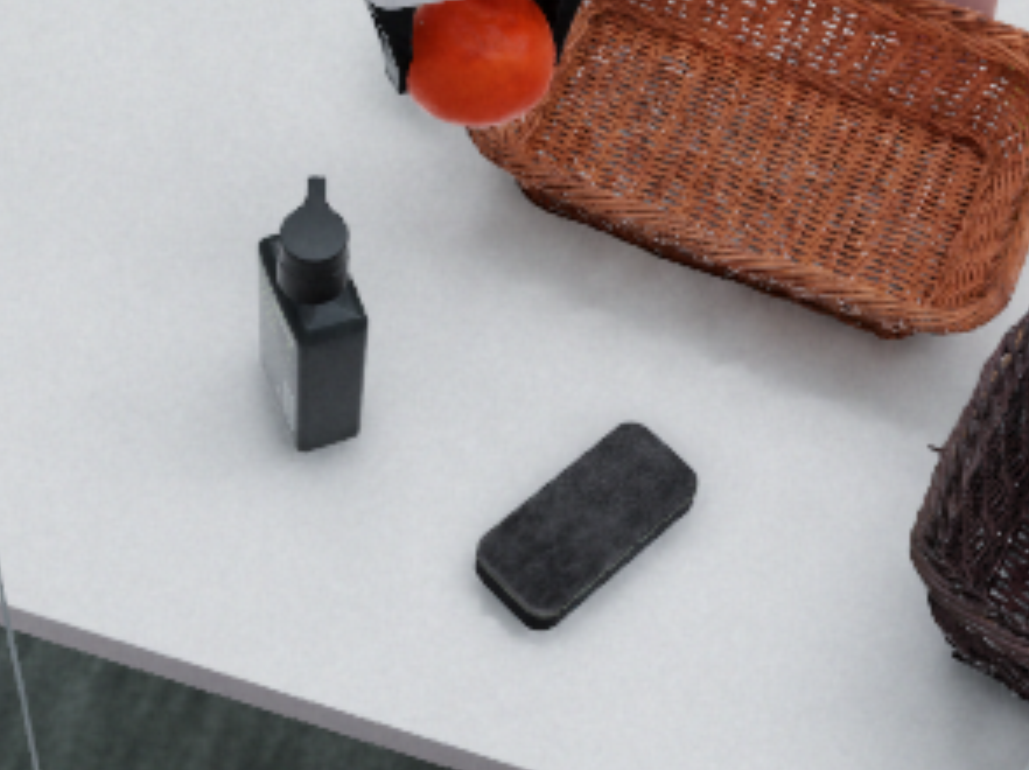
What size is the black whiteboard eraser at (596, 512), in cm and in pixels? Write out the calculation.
Real size ≈ 11.2 cm
Opposite edges: (499, 597), (671, 449)
Size in pixels = √((671 - 499)² + (597 - 449)²) = 227 px
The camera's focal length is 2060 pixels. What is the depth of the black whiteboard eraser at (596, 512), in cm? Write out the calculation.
Distance from the camera = focal length · real size / size in pixels = 2060 · 11.2 / 227 = 101.6 cm
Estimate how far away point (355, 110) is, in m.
1.129
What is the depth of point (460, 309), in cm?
105.2
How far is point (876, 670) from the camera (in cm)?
94.5
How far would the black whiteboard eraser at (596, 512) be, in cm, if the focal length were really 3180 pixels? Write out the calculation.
Distance from the camera = focal length · real size / size in pixels = 3180 · 11.2 / 227 = 156.9 cm
